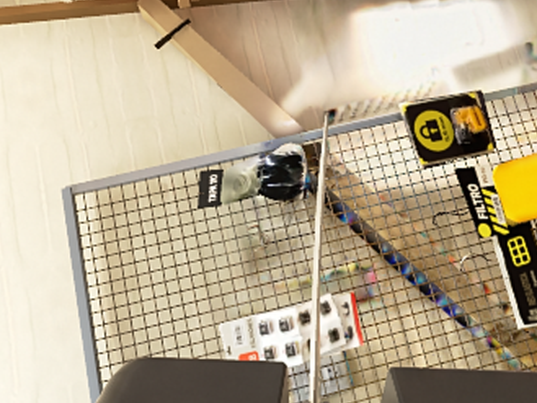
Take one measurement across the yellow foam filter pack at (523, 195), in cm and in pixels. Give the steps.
True size ≈ 12.4 cm
Edge pixels: (510, 161), (533, 220)
Size in the image = √((533 − 510)² + (220 − 161)²) = 63 px
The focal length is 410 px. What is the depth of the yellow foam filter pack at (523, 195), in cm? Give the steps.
Distance = focal length × true size ÷ size in the image = 410 × 12.4 ÷ 63 = 80.7 cm
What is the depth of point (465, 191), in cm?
81.6
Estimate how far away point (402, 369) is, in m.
0.05
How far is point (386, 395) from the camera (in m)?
0.05
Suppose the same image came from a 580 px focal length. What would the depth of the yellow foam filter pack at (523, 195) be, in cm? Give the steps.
Distance = focal length × true size ÷ size in the image = 580 × 12.4 ÷ 63 = 114.2 cm
